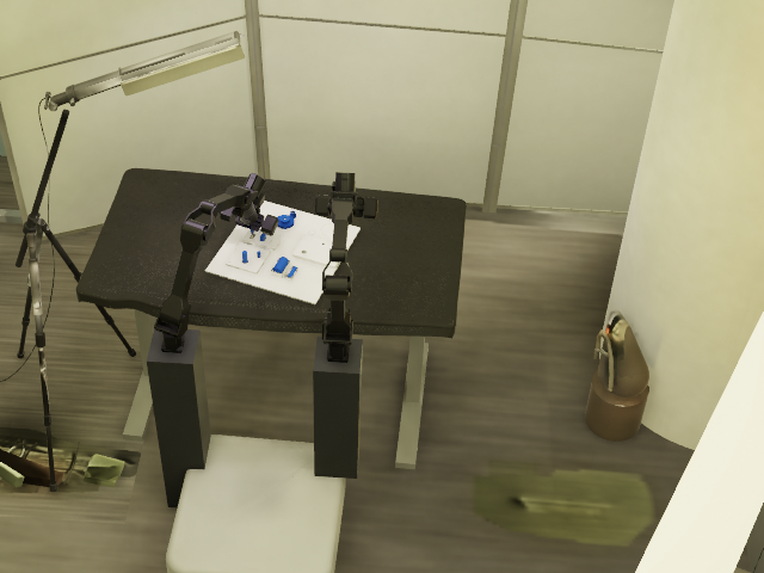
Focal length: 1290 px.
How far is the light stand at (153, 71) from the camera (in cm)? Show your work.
True size ≈ 60.8 cm
Edge pixels: (44, 106), (239, 45)
Size in pixels = √((239 − 44)² + (106 − 45)²) = 204 px
Depth = focal length × true size ÷ size in pixels = 1290 × 60.8 ÷ 204 = 384.5 cm
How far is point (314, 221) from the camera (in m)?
4.319
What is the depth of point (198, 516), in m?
4.097
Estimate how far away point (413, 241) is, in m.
4.271
